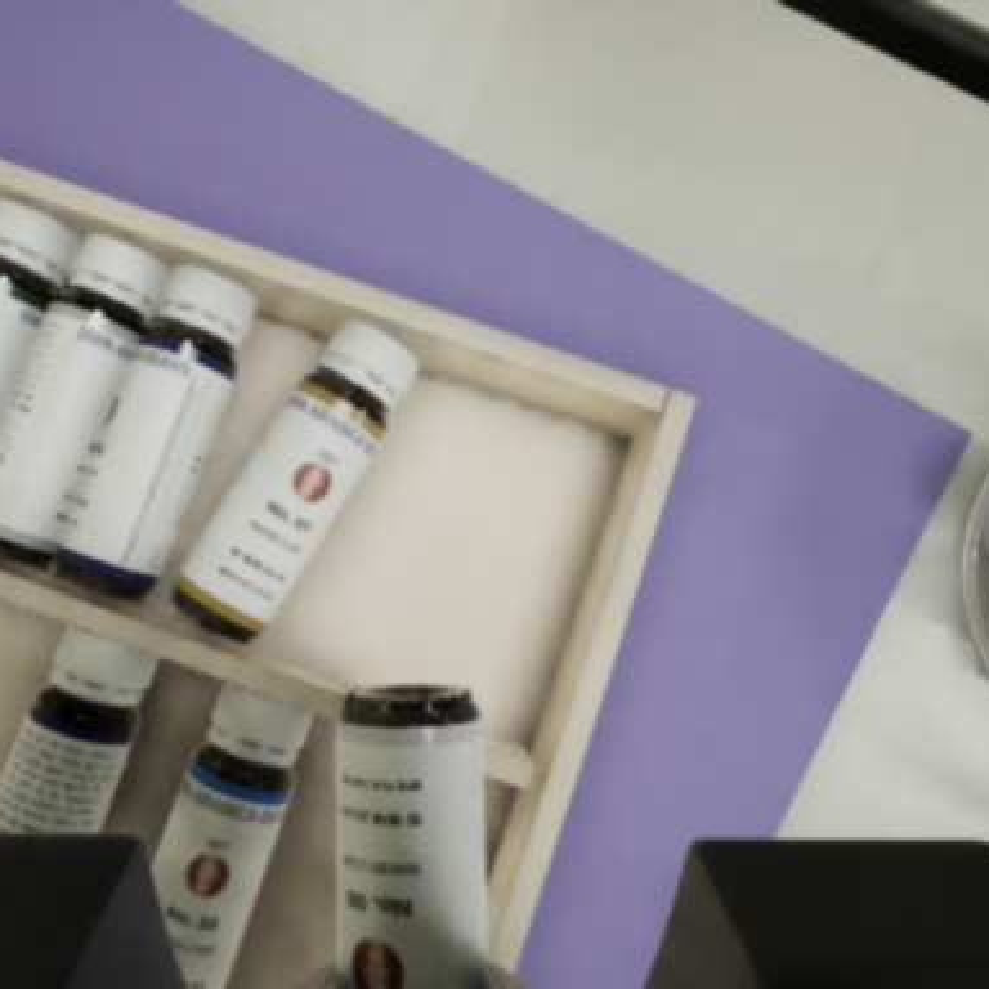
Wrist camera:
### How much lateral travel brings the tool tip in line with the white-labeled bottle at <104, 518>?
Left: 6.8 cm

